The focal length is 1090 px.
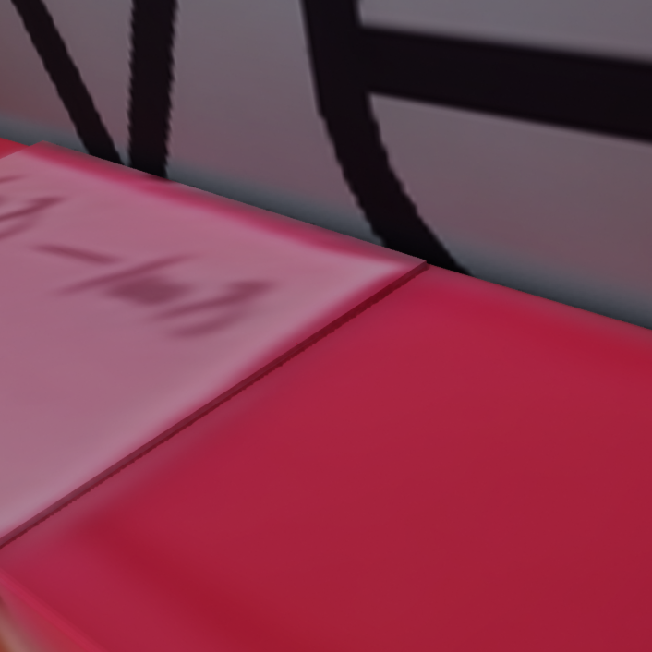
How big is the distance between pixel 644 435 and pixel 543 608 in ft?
0.106

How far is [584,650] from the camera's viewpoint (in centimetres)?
11.4

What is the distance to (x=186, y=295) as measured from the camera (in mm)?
189

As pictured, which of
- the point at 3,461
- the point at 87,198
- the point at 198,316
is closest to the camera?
the point at 3,461

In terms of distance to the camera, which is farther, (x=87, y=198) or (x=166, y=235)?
(x=87, y=198)

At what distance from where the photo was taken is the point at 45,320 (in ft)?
0.617

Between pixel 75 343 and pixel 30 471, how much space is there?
33mm

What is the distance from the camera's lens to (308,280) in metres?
0.187

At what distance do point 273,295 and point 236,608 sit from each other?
6.9 centimetres

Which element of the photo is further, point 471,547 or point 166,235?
point 166,235

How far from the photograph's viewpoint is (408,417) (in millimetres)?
152

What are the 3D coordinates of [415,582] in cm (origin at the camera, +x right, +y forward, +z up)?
(1.0, 12.6, -2.9)

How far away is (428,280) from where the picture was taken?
0.183 meters

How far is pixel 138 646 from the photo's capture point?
12.4 centimetres

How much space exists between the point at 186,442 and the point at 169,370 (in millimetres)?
18

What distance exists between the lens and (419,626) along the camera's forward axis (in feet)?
0.394

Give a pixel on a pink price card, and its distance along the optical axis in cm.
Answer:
(5,271), 20.7 cm

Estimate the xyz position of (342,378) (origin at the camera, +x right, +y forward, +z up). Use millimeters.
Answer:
(2, 162, -8)
